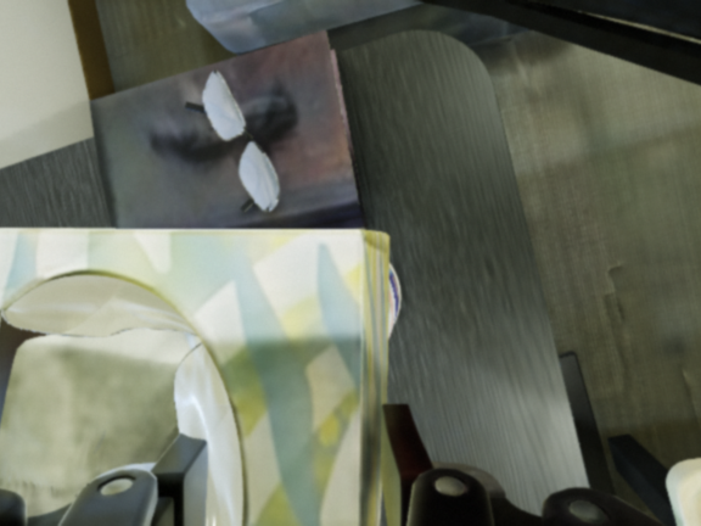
the surface at (x=149, y=161) or the surface at (x=585, y=168) in front: The surface at (x=149, y=161)
the surface at (x=516, y=163) or the glasses at (x=258, y=166) in front: The glasses at (x=258, y=166)
the surface at (x=99, y=396) or the surface at (x=610, y=491) in front: The surface at (x=99, y=396)
the surface at (x=695, y=395) or the surface at (x=229, y=235) in front: The surface at (x=229, y=235)
